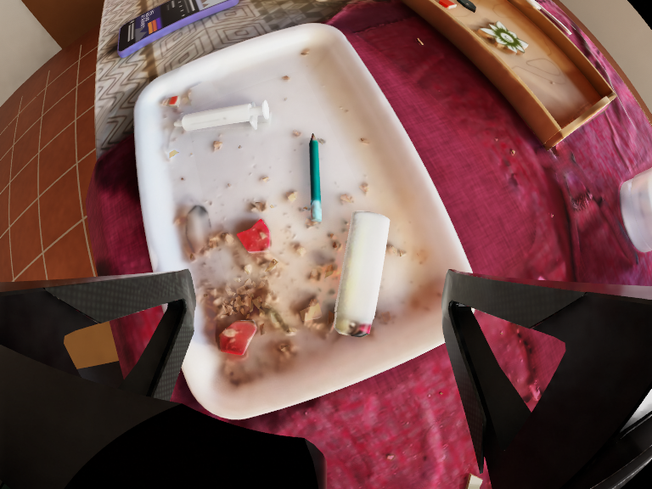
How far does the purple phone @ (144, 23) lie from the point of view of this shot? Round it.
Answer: It's roughly 25 cm from the lens.
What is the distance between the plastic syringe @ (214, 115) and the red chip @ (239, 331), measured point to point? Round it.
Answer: Roughly 16 cm.
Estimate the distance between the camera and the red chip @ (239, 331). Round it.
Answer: I'd say 18 cm.
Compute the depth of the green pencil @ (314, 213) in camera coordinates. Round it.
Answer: The camera is 19 cm from the green pencil @ (314, 213).
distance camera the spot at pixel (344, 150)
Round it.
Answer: 21 cm.
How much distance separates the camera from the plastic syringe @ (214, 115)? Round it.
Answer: Maybe 20 cm.
